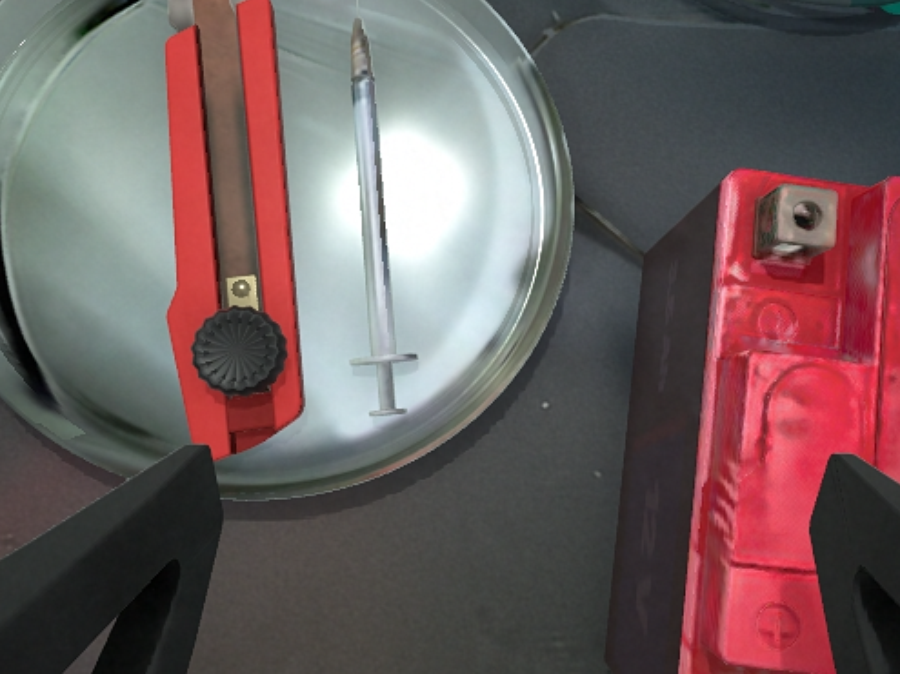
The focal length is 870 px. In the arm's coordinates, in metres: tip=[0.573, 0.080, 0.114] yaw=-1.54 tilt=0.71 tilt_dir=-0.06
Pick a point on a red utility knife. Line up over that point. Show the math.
Red utility knife: at (217, 202)
Where the gripper would land: (475, 459)
Gap right in the image ≈ -0.069 m
Gap up in the image ≈ 0.063 m
Image right, in the arm's axes = (cos(yaw), sin(yaw)) = (cos(-1.54), sin(-1.54)) = (0.031, -1.000)
Image up, in the arm's axes = (-sin(yaw), cos(yaw)) = (1.000, 0.031)
Move = gap right × image right + gap up × image up = -0.069 × (0.031, -1.000) + 0.063 × (1.000, 0.031) = (0.061, 0.071) m
New position = tip + move = (0.573, 0.080) + (0.061, 0.071) = (0.634, 0.151) m
Length of the move = √(0.061² + 0.071²) = 0.094 m
Lined up before the move (within 0.02 m)? 0.094 ≥ 0.02, so no
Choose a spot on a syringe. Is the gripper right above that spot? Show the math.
Syringe: at (375, 289)
Where the gripper would land: (475, 459)
Gap right in the image ≈ -0.028 m
Gap up in the image ≈ 0.042 m
Image right, in the arm's axes = (cos(yaw), sin(yaw)) = (cos(-1.54), sin(-1.54)) = (0.031, -1.000)
Image up, in the arm's axes = (-sin(yaw), cos(yaw)) = (1.000, 0.031)
Move = gap right × image right + gap up × image up = -0.028 × (0.031, -1.000) + 0.042 × (1.000, 0.031) = (0.041, 0.029) m
New position = tip + move = (0.573, 0.080) + (0.041, 0.029) = (0.614, 0.109) m
Length of the move = √(0.041² + 0.029²) = 0.050 m
Lined up (within 0.02 m)? 0.050 ≥ 0.02, so no
